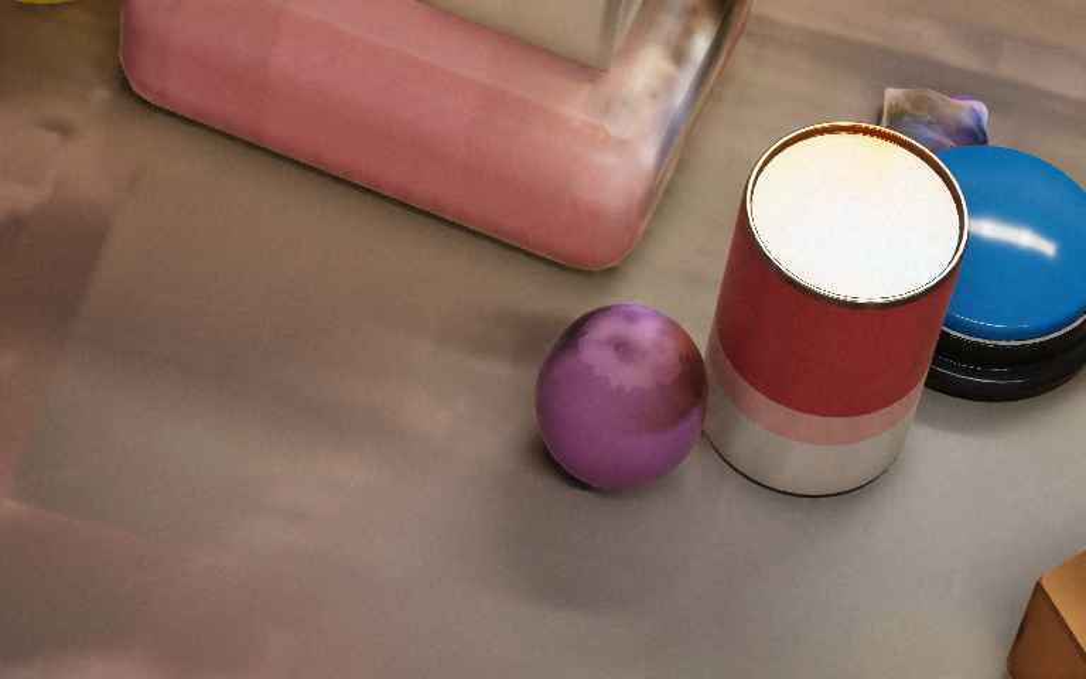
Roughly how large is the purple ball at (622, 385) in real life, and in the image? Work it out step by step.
Physical size ≈ 5.6 cm
Edge pixels: (622, 302), (622, 489)
Size in pixels = 489 - 302 = 187 px
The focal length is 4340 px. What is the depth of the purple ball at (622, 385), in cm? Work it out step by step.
Depth = focal length · physical size / size in pixels = 4340 · 5.6 / 187 = 130.0 cm
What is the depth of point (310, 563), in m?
1.289
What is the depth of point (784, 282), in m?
1.243
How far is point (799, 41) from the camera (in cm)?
142.5
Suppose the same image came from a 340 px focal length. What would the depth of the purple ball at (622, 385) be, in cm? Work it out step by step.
Depth = focal length · physical size / size in pixels = 340 · 5.6 / 187 = 10.2 cm
